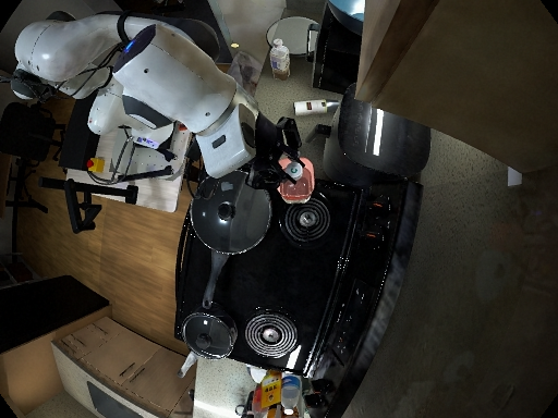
Measured in 3D, the distance from the kitchen cabinet near (x=136, y=353) to the wooden cabinet near (x=389, y=36) is 222.9 cm.
Measured in 3D, the distance from point (x=353, y=291) to point (x=317, y=251) is 21.9 cm.
Measured in 3D, the distance from point (x=492, y=355) to point (x=436, y=139) is 53.0 cm.
Measured in 3D, the distance from point (x=136, y=243) to point (x=468, y=51) is 222.5 cm.
